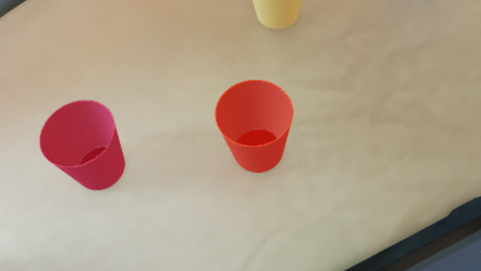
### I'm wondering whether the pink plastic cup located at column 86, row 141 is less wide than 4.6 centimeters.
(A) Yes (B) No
(B)

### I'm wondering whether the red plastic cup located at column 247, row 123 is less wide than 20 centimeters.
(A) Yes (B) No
(A)

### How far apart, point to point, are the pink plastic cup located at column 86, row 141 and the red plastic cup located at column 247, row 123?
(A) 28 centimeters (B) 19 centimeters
(B)

